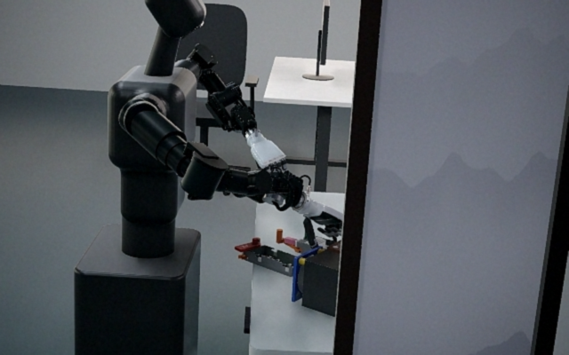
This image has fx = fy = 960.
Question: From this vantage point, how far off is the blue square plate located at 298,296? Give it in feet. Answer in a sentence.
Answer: The blue square plate located at 298,296 sits about 7.8 ft away.

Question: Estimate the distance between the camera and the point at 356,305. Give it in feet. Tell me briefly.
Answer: Somewhere near 6.5 ft.

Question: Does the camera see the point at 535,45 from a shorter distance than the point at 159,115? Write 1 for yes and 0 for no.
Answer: 1

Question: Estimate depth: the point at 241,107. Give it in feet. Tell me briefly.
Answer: The point at 241,107 sits about 9.7 ft away.

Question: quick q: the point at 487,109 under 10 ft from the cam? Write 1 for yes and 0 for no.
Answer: 1

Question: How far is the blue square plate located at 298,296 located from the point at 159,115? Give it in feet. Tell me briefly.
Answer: approx 1.8 ft

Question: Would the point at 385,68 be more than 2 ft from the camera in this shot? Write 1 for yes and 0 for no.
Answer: 1

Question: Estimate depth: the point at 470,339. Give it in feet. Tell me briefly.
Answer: Approximately 6.7 ft.

